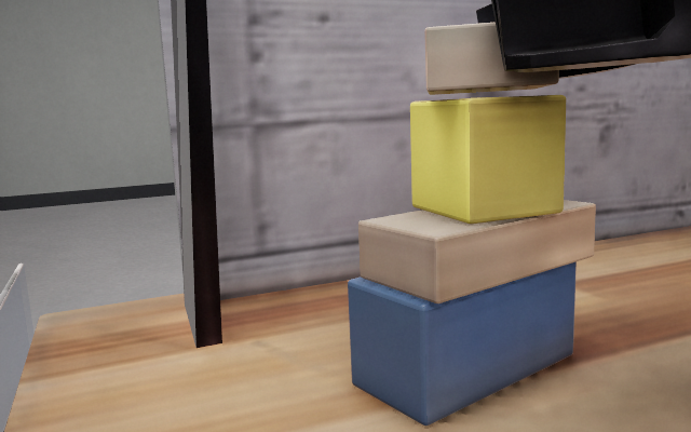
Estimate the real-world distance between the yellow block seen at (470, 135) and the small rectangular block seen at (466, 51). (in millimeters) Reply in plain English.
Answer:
Around 19 mm.
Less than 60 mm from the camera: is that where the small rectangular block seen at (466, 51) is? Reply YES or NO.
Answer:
NO
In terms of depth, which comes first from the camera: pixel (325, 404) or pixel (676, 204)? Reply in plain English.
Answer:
Looks like pixel (325, 404).
